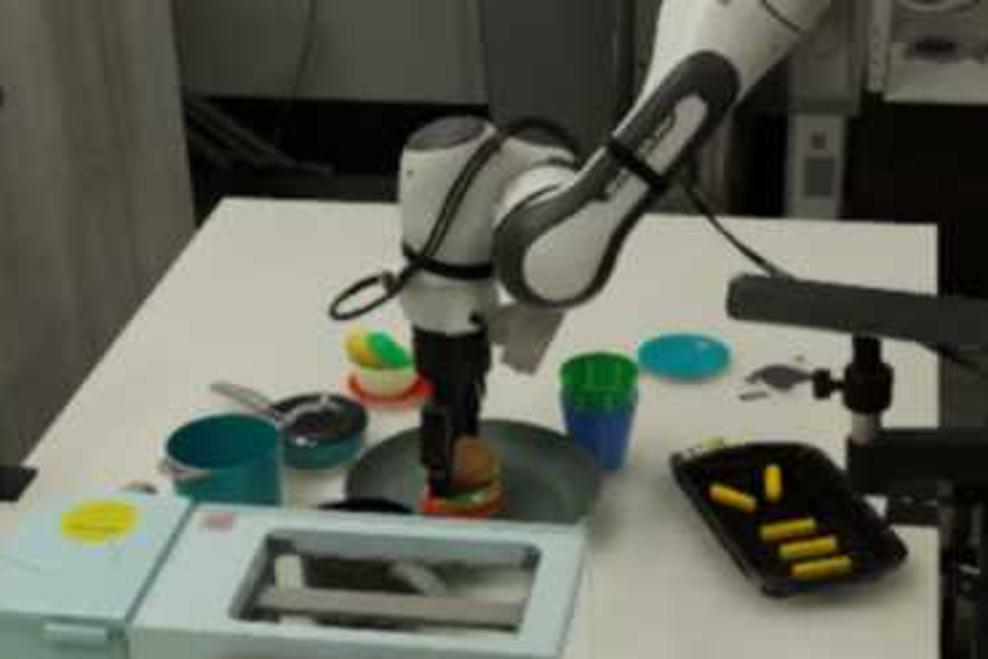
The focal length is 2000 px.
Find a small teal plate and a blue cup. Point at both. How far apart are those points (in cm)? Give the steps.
Small teal plate: pixel (663, 348), depth ≈ 221.1 cm
Blue cup: pixel (618, 428), depth ≈ 195.9 cm
Gap in the image plane ≈ 12.8 cm
Depth gap = 221.1 - 195.9 = 25.2 cm
Straight-line distance = √(gap in the image plane² + depth gap²) = √(12.8² + 25.2²) = 28.3 cm
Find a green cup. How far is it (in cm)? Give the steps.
Position in the image: (591, 377)
Edge pixels: (561, 381), (637, 381)
Apparent size = 637 - 561 = 76 px
Real size ≈ 7.5 cm
Depth = focal length · real size / apparent size = 2000 · 7.5 / 76 = 197.4 cm
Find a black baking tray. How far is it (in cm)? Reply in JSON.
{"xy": [773, 580], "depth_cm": 176.7}
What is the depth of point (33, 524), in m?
1.564
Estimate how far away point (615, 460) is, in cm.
198.6
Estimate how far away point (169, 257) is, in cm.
349.0
